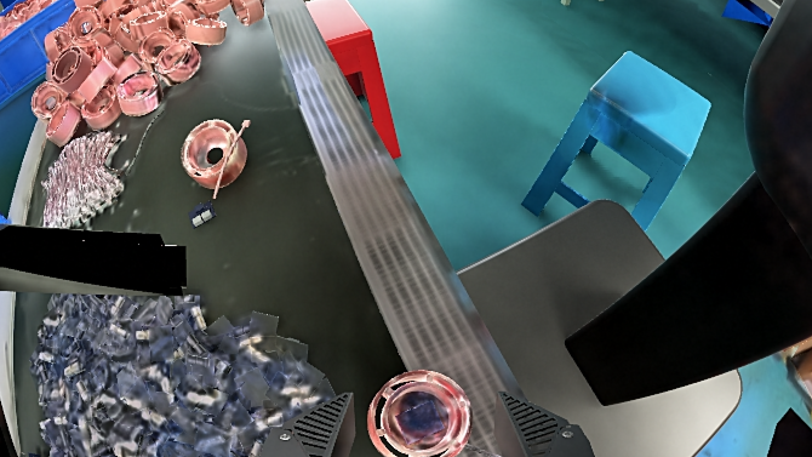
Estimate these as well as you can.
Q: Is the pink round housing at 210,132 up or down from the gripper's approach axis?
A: Up
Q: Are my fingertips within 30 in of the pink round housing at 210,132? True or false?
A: True
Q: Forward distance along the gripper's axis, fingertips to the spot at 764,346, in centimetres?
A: 4.0 cm
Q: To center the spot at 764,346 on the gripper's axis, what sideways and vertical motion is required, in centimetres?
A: Right: 30.9 cm; down: 2.1 cm
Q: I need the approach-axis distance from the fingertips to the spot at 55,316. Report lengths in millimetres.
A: 21 mm
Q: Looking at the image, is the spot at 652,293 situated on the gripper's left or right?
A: Right
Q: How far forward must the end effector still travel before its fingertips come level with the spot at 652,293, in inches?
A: 7.0 in
